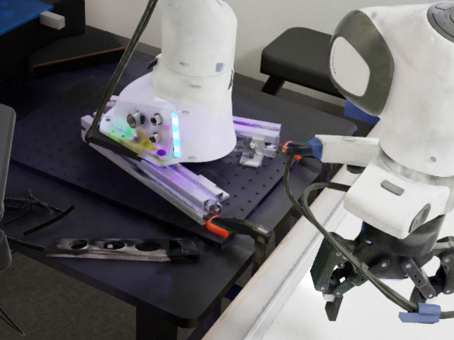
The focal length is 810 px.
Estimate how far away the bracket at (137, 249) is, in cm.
114.8
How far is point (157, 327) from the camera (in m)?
1.547
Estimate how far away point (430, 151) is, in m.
0.706
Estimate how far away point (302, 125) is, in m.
1.493
